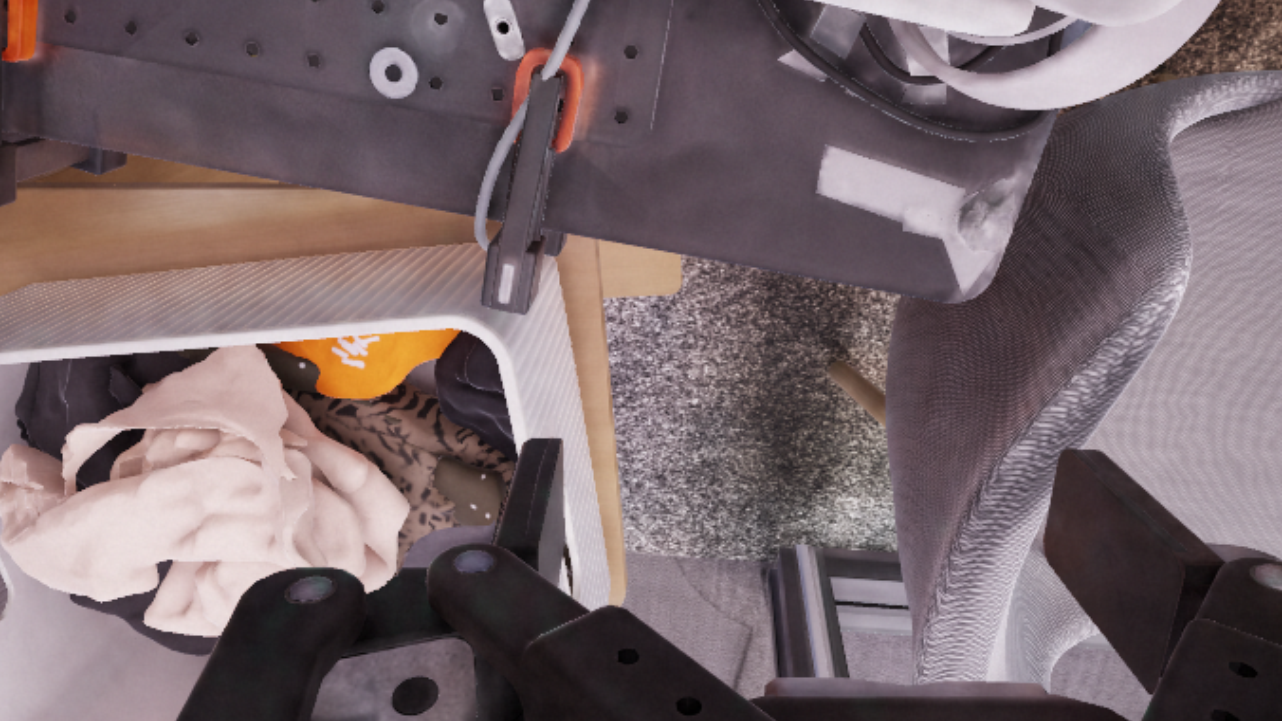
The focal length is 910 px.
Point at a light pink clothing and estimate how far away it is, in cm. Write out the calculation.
Pixel: (207, 446)
Edge pixels: (47, 585), (346, 446)
Span in the image = √((346 - 47)² + (585 - 446)²) = 330 px
Actual span ≈ 18.1 cm
Distance = focal length · actual span / span in the image = 910 · 18.1 / 330 = 49.9 cm
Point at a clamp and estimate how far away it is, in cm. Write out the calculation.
Pixel: (528, 171)
Edge pixels: (515, 313), (554, 76)
Span in the image = √((554 - 515)² + (313 - 76)²) = 240 px
Actual span ≈ 9.4 cm
Distance = focal length · actual span / span in the image = 910 · 9.4 / 240 = 35.6 cm
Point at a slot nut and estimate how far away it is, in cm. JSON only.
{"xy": [505, 10], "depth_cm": 35.0}
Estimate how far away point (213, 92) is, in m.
0.388
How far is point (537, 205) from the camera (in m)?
0.361
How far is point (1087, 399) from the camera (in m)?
0.390
